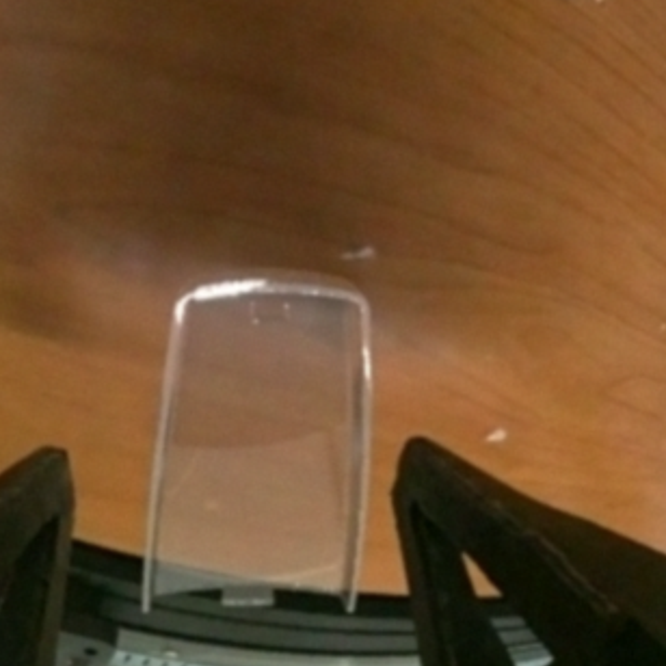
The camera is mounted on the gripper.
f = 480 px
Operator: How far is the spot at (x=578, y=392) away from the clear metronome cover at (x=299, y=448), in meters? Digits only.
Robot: 0.10
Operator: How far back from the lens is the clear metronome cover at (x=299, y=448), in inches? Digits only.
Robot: 5
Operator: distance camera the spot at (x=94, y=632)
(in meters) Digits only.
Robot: 0.15
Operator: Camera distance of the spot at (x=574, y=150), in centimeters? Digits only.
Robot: 10
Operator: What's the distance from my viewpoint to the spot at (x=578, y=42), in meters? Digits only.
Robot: 0.09
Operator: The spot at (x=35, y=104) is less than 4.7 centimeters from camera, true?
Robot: No.
